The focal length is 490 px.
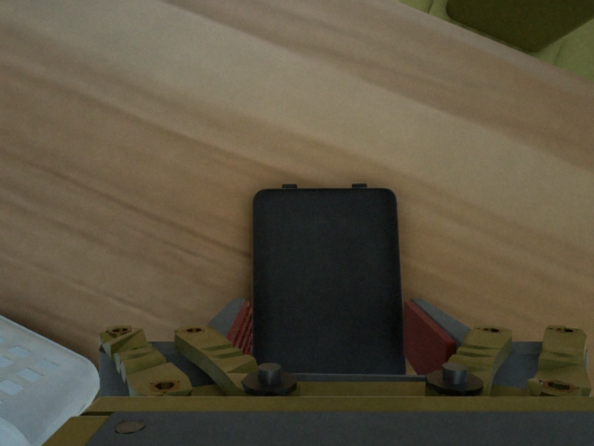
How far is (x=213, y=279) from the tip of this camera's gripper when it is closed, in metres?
0.061

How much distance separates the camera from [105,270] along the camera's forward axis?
22.8 cm

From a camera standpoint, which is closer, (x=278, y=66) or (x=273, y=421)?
(x=273, y=421)

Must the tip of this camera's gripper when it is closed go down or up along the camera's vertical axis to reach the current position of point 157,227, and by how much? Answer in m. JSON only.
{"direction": "up", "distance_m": 0.040}

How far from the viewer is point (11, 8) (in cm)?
22.3

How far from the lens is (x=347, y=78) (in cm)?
22.3

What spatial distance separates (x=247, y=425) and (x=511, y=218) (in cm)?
19.2

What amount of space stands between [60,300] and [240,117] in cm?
12.0

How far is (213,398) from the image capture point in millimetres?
78

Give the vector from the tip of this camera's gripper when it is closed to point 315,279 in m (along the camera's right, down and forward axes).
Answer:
(-0.004, -0.017, 0.010)

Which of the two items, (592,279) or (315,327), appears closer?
(315,327)

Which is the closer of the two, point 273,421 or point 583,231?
point 273,421

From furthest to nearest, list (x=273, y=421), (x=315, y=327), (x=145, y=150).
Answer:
(x=145, y=150), (x=315, y=327), (x=273, y=421)

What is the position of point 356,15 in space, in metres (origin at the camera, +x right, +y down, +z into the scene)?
(0.027, -0.094, 0.222)

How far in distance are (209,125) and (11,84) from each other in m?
0.093

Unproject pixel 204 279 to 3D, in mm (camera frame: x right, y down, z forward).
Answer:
(-43, 26, 228)

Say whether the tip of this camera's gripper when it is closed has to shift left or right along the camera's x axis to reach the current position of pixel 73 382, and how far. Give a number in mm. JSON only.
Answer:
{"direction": "left", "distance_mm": 105}

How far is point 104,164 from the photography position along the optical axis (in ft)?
0.741

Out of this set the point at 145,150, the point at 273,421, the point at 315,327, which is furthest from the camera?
the point at 145,150

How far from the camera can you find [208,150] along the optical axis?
22.5 centimetres

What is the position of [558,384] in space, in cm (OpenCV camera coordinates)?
(5.0, 3.1, 9.3)

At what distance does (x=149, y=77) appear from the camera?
22.4 cm

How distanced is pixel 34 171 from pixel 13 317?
69 mm

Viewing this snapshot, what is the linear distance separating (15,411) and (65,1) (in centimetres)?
17.5

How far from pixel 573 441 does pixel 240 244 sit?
176mm

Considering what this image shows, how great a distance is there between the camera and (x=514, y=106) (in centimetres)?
22.3

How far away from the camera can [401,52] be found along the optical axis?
8.76 inches
